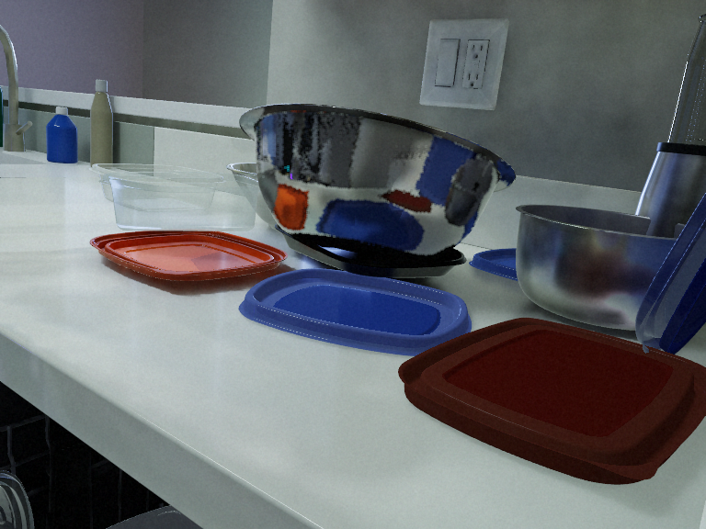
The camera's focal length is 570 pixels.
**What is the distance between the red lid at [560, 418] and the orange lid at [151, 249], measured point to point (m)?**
I get 0.456 meters.

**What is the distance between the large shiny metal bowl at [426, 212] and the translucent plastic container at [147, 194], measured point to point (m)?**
I get 0.277 meters.

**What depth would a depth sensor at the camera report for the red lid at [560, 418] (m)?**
I'd estimate 0.304 meters.

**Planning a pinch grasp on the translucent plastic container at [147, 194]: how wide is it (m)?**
Roughly 0.059 meters.

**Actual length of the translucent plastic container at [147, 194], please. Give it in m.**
Estimated 0.166 meters.

